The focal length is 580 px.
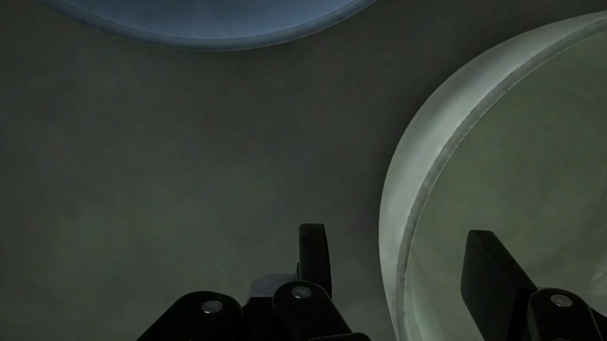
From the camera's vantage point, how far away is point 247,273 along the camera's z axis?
24.8cm

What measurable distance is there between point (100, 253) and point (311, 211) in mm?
88

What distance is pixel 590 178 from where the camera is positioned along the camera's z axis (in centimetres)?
25.1

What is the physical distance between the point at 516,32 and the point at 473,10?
0.02m

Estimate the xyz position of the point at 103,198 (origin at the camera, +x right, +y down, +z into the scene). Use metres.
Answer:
(-0.079, 0.011, 0.228)

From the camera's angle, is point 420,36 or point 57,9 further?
point 420,36

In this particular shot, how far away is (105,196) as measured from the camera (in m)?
0.23

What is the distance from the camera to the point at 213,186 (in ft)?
0.76

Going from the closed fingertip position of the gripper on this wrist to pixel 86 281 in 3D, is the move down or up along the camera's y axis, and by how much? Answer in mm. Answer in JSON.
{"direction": "down", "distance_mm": 22}

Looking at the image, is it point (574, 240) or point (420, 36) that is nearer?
point (420, 36)

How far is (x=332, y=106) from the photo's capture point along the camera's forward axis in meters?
0.23

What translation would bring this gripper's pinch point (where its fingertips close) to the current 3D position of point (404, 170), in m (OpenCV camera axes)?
(0.004, -0.024, 0.005)

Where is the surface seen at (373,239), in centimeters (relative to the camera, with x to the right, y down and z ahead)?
(3.1, 3.0, 25.2)

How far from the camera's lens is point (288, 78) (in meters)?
0.22

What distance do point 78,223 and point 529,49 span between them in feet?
0.58

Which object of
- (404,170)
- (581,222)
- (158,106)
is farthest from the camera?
(581,222)

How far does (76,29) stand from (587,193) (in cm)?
22.0

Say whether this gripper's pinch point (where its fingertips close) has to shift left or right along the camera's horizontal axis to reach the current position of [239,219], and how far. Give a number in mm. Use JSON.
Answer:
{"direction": "left", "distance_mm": 53}

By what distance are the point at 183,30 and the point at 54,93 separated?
86 mm

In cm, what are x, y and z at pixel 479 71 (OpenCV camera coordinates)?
(5.2, -2.9, 16.9)

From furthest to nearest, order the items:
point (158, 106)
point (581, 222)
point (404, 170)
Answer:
point (581, 222), point (158, 106), point (404, 170)

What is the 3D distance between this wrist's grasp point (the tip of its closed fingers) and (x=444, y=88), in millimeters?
57

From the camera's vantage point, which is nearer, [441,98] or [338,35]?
[441,98]

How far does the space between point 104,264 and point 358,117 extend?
12.0 cm

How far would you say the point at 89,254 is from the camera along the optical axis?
234 millimetres

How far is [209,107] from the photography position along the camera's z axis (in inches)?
8.76

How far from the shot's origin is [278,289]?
122 mm
